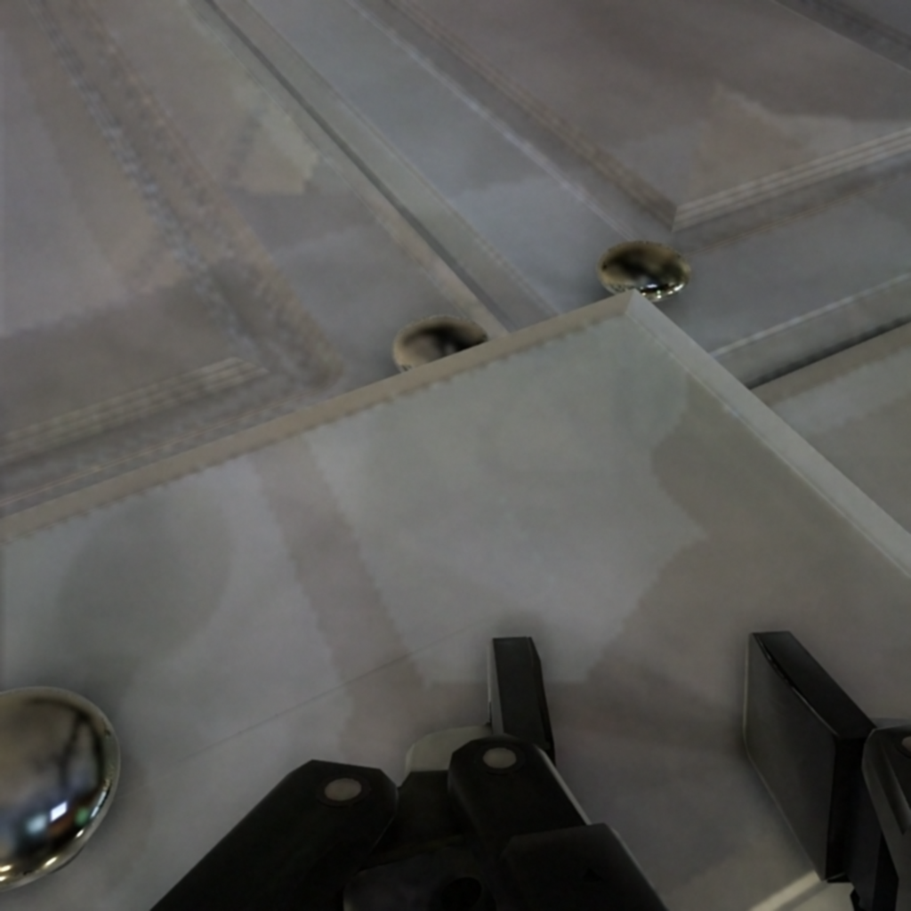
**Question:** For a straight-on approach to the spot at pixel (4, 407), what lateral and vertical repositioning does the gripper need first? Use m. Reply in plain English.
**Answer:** 0.17 m left and 0.02 m up should do it.

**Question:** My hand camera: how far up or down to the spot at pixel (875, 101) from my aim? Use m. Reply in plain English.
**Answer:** 0.13 m up in the wrist view.

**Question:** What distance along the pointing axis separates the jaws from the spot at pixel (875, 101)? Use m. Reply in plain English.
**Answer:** 0.31 m ahead.

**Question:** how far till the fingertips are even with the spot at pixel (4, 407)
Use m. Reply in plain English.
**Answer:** About 0.16 m along the axis.

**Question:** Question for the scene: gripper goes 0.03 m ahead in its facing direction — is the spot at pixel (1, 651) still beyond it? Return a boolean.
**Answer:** False

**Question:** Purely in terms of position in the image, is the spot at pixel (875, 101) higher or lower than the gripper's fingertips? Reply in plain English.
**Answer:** The spot at pixel (875, 101) is higher in the image.

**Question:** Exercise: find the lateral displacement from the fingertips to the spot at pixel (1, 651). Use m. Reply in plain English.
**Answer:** I'd say 0.11 m left.

